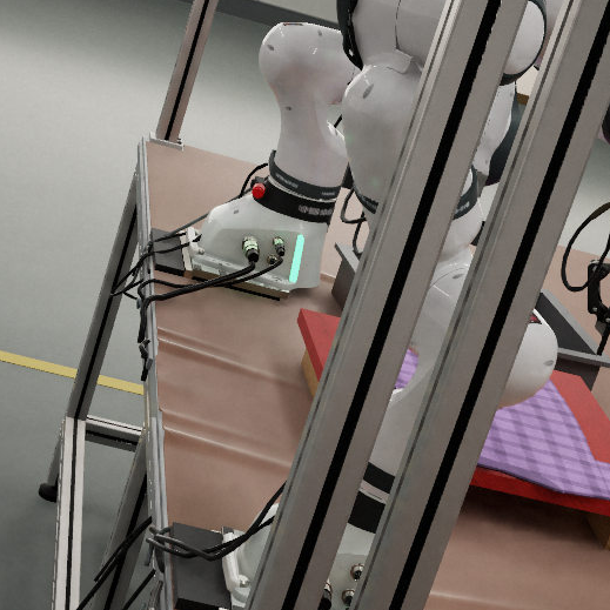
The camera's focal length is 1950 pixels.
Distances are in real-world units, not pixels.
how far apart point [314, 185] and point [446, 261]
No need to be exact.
Around 4 feet.

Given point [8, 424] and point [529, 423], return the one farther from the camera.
Point [8, 424].

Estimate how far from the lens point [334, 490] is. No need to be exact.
Around 4 feet.

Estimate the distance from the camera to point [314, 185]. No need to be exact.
Around 10 feet.

